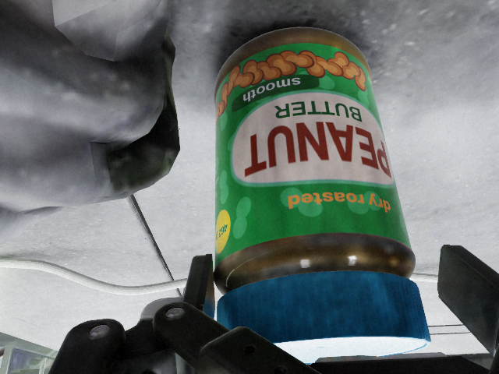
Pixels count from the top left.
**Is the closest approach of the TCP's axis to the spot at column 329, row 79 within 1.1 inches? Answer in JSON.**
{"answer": false}

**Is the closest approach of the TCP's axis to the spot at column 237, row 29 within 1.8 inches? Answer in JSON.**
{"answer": false}

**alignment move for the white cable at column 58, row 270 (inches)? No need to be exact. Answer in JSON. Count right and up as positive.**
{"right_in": -8, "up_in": -4}

